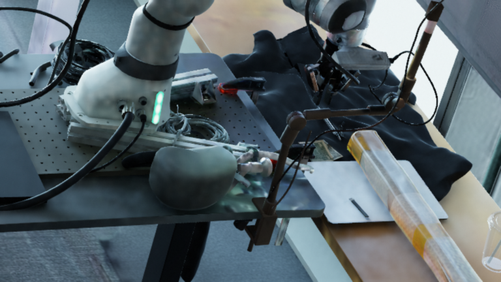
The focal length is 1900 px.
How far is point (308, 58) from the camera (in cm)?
454.5
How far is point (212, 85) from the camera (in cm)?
413.4
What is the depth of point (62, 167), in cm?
377.5
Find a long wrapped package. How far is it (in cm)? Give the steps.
Position in the image: (412, 217)
Edges: (396, 222), (425, 201)
Size in the image = sqrt((425 - 396)^2 + (222 - 201)^2) = 36 px
Real size ≈ 7.8 cm
Depth = focal length * real size / size in the image = 1900 * 7.8 / 36 = 411.7 cm
